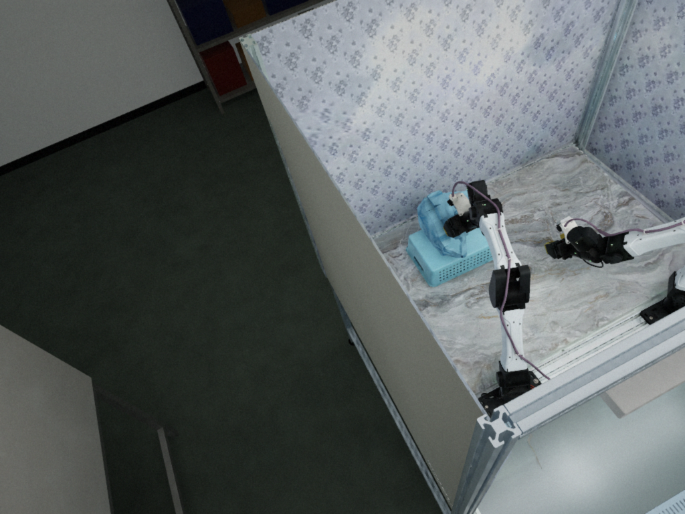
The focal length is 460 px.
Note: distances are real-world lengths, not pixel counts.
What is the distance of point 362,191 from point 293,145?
65.1 cm

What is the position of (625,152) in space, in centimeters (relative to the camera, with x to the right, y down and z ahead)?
(111.1, -40.9, 180.0)

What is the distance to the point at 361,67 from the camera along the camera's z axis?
1.28 metres

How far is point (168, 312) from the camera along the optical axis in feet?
9.02

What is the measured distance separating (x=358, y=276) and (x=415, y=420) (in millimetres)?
483

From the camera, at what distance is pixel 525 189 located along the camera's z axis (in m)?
1.85

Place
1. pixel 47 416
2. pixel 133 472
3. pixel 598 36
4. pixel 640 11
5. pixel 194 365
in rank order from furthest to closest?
pixel 194 365, pixel 133 472, pixel 598 36, pixel 640 11, pixel 47 416

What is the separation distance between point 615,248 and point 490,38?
0.73m

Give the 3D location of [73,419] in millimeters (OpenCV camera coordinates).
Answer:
(-875, 530, 1489)

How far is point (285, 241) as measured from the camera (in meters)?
2.91

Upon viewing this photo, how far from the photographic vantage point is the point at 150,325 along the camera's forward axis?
8.905 feet

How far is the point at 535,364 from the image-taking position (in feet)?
4.76

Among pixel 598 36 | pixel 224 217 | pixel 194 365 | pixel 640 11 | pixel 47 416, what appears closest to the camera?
pixel 47 416

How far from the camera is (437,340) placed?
0.59 meters

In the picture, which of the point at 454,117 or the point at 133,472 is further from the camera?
the point at 133,472

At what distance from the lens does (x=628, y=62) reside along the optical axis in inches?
63.41

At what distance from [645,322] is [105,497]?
1817 mm

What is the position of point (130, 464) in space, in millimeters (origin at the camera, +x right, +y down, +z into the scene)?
(-1047, 1027, 2265)

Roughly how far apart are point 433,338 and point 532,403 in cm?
16.2

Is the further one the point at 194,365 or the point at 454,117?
the point at 194,365

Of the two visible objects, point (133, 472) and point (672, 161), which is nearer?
point (672, 161)

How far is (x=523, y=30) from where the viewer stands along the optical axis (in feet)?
4.69

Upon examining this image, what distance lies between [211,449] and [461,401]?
1.98m
